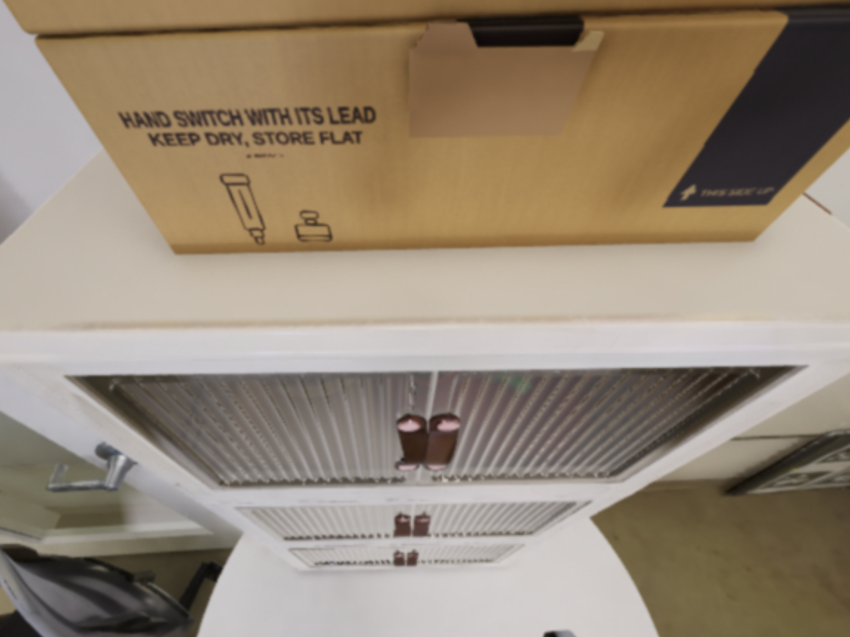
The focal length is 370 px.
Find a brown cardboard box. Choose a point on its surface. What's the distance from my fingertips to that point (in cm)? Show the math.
Where the fingertips would meet: pixel (382, 611), depth ~ 10.9 cm
Brown cardboard box: pixel (537, 139), depth ~ 14.9 cm
Forward = object depth - fingertip depth = 14.9 - 10.9 = 4.0 cm
Right of the fingertips ~ 6.2 cm
Down from the fingertips ~ -16.2 cm
Straight-line distance = sqrt(forward**2 + right**2 + down**2) = sqrt(4.0**2 + 6.2**2 + (-16.2)**2) = 17.8 cm
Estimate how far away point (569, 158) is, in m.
0.156
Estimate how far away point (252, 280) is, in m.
0.180
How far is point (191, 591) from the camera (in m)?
1.268
